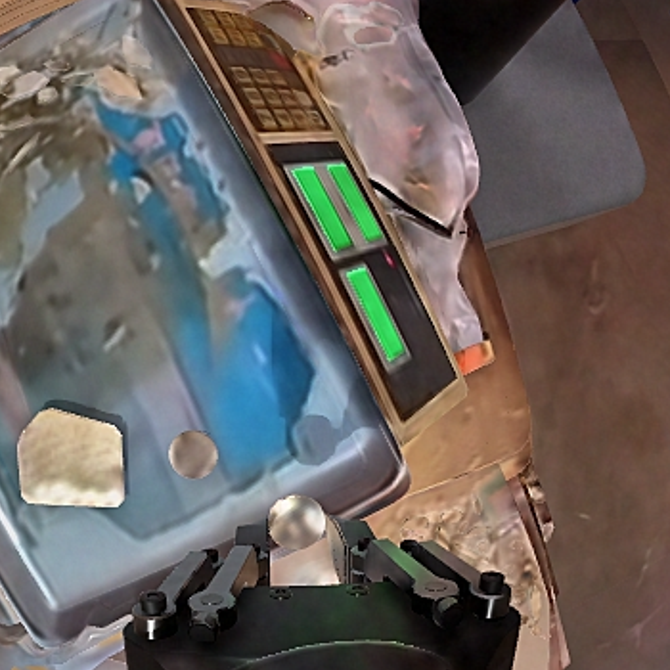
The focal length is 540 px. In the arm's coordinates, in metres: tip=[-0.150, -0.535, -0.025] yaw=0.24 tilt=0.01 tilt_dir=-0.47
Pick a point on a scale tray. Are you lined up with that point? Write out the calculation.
Scale tray: pixel (148, 343)
Where the gripper would land: (290, 493)
Offset right in the image ≈ -0.071 m
Offset up in the image ≈ 0.077 m
Image right, in the arm's axes = (cos(yaw), sin(yaw)) = (cos(0.24), sin(0.24)) = (0.971, 0.238)
Image up, in the arm's axes = (-sin(yaw), cos(yaw)) = (-0.238, 0.971)
Move = offset right × image right + offset up × image up = -0.071 × (0.971, 0.238) + 0.077 × (-0.238, 0.971) = (-0.087, 0.058) m
Goal = tip + move = (-0.150, -0.535) + (-0.087, 0.058) = (-0.237, -0.477) m
Length of the move = √((-0.087)² + 0.058²) = 0.105 m
Lined up (within 0.02 m)? 0.105 ≥ 0.02, so no
